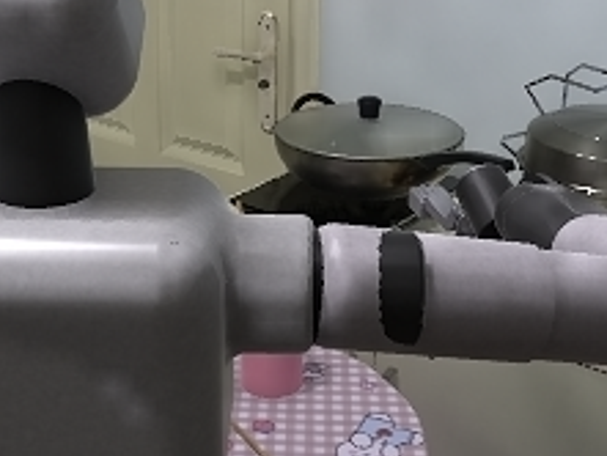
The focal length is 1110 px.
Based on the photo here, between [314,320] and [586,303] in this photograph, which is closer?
[314,320]

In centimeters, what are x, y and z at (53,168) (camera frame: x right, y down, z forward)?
(-17.0, -4.0, 74.7)

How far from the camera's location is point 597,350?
83.6 cm

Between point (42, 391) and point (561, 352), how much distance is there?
37.7cm

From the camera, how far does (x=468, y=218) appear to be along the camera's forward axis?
1181 mm

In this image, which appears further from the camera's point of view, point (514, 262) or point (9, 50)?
point (514, 262)

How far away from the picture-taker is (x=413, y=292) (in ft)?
2.51

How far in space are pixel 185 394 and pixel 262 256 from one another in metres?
0.11

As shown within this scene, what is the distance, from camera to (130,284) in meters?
0.69

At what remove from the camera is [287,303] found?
75.6cm

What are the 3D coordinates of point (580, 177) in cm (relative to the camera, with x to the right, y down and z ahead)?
(39.6, -7.3, 159.3)

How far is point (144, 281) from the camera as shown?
2.266ft

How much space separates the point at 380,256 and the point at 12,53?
0.28 metres

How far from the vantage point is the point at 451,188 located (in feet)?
6.44

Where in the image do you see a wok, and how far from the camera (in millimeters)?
(363, 177), 1806 millimeters

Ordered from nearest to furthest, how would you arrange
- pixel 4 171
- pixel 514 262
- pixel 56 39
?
pixel 56 39 < pixel 4 171 < pixel 514 262

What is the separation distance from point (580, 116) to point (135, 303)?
1143mm

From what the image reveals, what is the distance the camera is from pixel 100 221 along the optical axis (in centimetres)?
72.5
